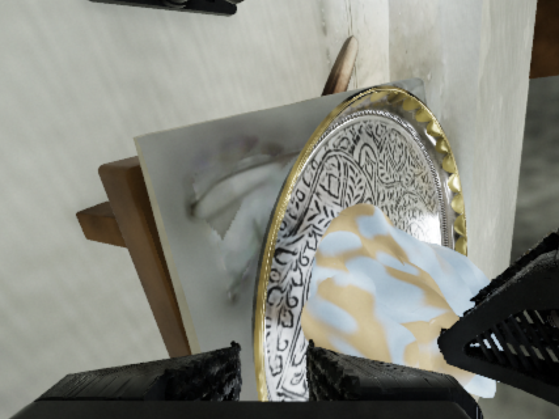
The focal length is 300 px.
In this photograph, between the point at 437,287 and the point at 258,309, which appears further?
the point at 437,287

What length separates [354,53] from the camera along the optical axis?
63.9 centimetres

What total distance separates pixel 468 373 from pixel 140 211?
0.195m

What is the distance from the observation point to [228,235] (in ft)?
0.518

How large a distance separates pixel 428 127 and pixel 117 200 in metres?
0.270

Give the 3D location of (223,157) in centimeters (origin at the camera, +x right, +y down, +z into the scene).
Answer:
(-2.8, -2.6, 15.5)

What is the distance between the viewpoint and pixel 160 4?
0.368m

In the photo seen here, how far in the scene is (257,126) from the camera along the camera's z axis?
0.556 ft

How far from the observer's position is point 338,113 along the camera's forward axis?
178 mm

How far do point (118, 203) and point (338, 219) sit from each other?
0.135 meters

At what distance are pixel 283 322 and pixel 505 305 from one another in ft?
0.367

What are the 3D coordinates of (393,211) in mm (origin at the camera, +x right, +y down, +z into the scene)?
(102, 2, 268)

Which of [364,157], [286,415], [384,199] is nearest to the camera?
[286,415]

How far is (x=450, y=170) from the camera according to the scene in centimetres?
32.2

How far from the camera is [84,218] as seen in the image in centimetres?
33.7

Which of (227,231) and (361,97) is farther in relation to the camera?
(361,97)

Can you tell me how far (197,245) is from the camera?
5.76 inches

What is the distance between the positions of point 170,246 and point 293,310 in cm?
8.6

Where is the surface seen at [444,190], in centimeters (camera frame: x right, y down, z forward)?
(18.6, -2.2, 33.6)

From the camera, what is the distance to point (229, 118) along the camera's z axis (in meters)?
0.165

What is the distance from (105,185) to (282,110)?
0.119 meters

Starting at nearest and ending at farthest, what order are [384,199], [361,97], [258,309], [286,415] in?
[286,415] < [258,309] < [361,97] < [384,199]

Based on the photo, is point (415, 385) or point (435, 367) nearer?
point (415, 385)
